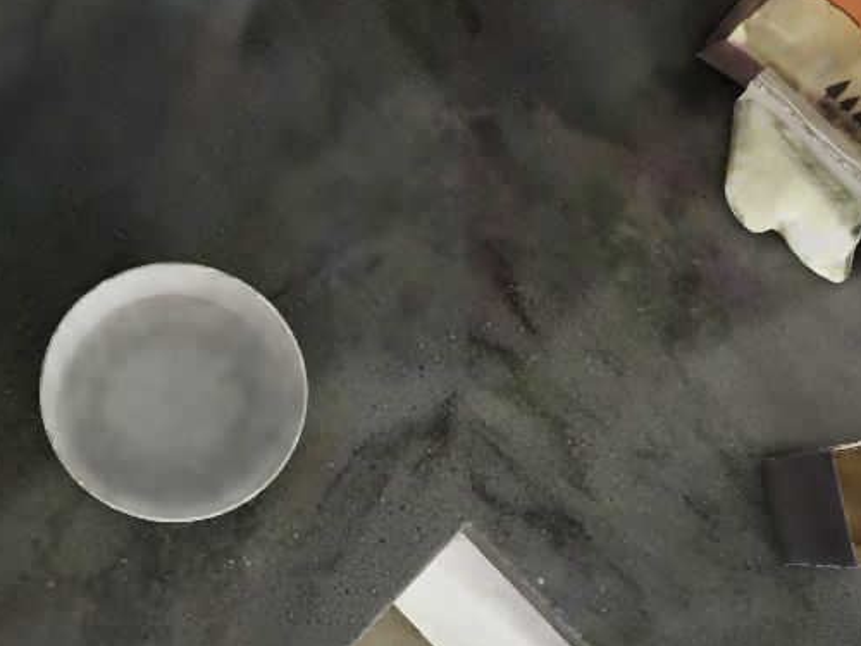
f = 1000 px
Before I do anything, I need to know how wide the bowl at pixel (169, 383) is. 6.8 inches.
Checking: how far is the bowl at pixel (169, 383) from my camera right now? 28.1 inches.
